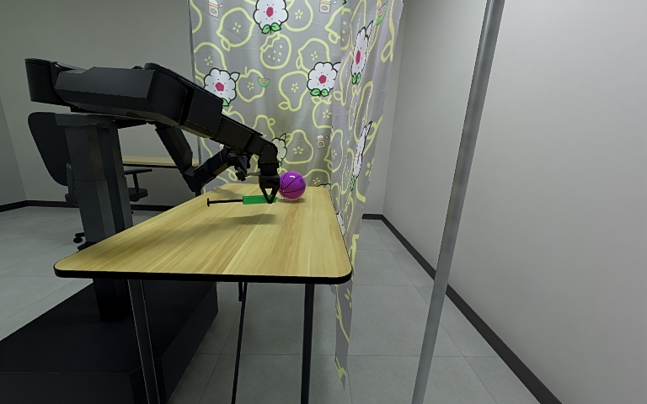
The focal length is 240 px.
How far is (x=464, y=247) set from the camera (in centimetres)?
151.9

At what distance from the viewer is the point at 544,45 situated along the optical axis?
103.9 centimetres

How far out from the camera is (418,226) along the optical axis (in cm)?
218.7

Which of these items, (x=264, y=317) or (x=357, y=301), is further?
(x=357, y=301)

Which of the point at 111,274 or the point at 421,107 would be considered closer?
the point at 111,274

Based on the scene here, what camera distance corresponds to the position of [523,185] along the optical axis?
1114 millimetres

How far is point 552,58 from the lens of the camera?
3.291ft

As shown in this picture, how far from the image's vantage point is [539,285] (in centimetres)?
101.6

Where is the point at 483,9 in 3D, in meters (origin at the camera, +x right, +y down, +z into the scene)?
(0.975, -1.169, 1.433)

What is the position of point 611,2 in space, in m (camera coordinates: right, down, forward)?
(0.985, -0.682, 0.808)

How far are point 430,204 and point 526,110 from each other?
3.219 feet

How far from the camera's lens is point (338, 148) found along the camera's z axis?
1.111 meters

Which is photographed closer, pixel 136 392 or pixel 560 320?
pixel 136 392

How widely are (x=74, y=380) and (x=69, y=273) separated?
624 millimetres

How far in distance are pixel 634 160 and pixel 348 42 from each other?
109.6 cm

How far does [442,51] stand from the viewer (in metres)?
1.888

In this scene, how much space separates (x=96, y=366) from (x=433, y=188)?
2.129m
